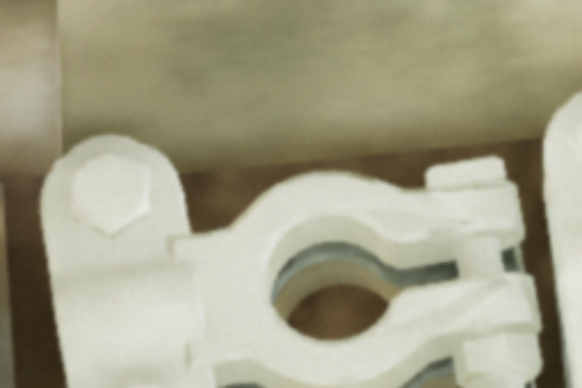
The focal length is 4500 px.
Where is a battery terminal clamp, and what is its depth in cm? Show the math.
Pixel: (128, 243)
Edge pixels: (57, 331), (500, 255)
Size in pixels = sqrt((500 - 57)^2 + (331 - 255)^2) = 449 px
Physical size: about 5.8 cm
Depth = focal length * physical size / size in pixels = 4500 * 5.8 / 449 = 58.1 cm
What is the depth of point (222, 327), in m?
0.578
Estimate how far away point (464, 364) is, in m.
0.582
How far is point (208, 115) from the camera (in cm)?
58.9
